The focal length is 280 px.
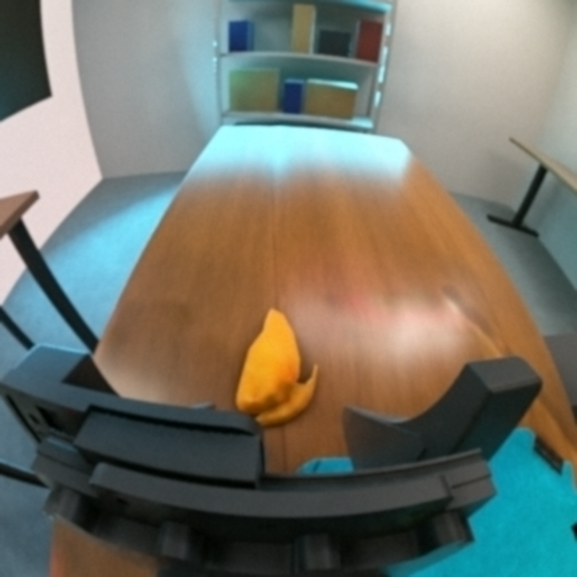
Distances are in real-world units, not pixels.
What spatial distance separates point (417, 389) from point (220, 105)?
6.222ft

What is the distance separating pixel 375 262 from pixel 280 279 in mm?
107

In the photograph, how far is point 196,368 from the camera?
0.20 meters

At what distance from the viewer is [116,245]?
1.44 metres

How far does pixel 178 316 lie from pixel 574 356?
624 mm

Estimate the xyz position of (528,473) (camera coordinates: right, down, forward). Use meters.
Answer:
(0.199, 0.154, 0.137)

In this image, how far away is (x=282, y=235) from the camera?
1.051 ft

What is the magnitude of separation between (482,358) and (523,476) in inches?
4.72

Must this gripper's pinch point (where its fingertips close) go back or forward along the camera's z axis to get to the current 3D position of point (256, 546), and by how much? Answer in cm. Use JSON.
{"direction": "back", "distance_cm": 12.1}

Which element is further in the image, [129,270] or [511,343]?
[129,270]

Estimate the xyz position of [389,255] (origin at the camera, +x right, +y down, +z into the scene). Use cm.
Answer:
(11.5, -3.8, 30.8)

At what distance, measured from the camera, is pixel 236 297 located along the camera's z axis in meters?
0.26

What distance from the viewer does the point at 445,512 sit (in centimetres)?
2.9

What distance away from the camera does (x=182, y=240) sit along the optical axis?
30.8 centimetres

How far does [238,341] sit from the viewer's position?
224 mm

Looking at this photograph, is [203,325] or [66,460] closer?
[66,460]

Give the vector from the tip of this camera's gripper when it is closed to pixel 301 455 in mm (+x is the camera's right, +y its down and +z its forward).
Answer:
(14, 40, 13)

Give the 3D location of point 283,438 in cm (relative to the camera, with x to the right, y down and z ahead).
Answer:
(-0.3, 10.1, 17.3)

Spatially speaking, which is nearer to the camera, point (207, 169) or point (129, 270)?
point (207, 169)

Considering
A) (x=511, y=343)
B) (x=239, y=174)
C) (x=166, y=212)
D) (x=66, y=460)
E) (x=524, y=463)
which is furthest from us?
(x=239, y=174)

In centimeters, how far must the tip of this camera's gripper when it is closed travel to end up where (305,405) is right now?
4.0

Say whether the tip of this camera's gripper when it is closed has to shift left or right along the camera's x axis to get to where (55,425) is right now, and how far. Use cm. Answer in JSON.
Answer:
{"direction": "left", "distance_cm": 4.4}

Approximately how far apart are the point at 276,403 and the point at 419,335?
14.4 cm

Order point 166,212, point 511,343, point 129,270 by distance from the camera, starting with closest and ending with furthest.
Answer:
point 511,343 < point 166,212 < point 129,270

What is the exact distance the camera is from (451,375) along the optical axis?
20.8cm

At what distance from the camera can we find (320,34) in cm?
119.1

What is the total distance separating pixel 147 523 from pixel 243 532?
0.02m
